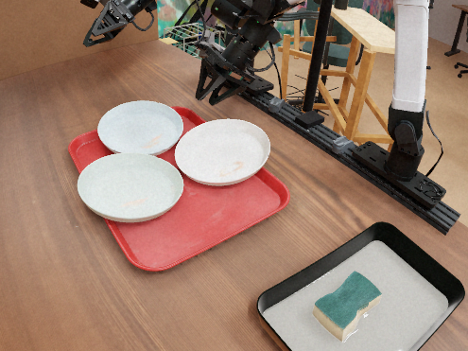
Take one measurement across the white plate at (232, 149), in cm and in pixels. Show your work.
Real size ~ 18.3 cm
Edge pixels: (174, 152), (269, 152)
Size in the image = 269 - 174 = 95 px
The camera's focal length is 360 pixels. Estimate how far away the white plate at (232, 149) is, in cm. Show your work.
Depth = focal length * real size / size in the image = 360 * 18.3 / 95 = 69.3 cm
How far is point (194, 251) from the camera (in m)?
0.52
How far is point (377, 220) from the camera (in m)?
0.59
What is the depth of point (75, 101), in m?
0.87
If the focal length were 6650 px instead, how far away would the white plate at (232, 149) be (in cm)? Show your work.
Depth = focal length * real size / size in the image = 6650 * 18.3 / 95 = 1281.0 cm
